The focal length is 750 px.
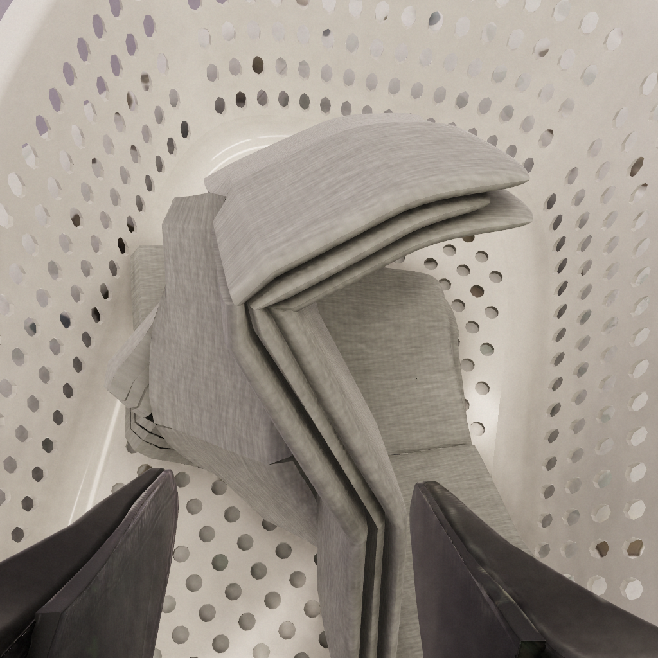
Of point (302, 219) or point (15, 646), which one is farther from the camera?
point (302, 219)

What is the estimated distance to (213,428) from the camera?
21.2cm

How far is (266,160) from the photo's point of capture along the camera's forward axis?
0.615 ft

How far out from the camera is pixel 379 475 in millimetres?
163

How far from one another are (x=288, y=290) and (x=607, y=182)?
0.20 m

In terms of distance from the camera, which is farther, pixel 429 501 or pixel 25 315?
pixel 25 315

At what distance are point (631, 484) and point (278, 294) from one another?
145 millimetres

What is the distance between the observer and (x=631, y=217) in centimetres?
27.0

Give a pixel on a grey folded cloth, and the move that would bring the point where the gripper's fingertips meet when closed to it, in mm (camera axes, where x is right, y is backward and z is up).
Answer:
[299,310], offset (1, -6, 30)

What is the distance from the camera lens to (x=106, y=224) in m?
0.33

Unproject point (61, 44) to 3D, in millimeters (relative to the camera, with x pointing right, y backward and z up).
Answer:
(-90, -252, 96)

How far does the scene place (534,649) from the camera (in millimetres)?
77

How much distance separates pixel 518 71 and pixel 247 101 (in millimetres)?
117

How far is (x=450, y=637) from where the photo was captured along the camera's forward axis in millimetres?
110

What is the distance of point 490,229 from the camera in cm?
14.8

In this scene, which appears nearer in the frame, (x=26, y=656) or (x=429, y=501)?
(x=26, y=656)

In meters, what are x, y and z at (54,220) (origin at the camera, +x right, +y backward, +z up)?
(-0.094, -0.259, 0.037)

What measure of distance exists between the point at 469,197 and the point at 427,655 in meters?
0.08
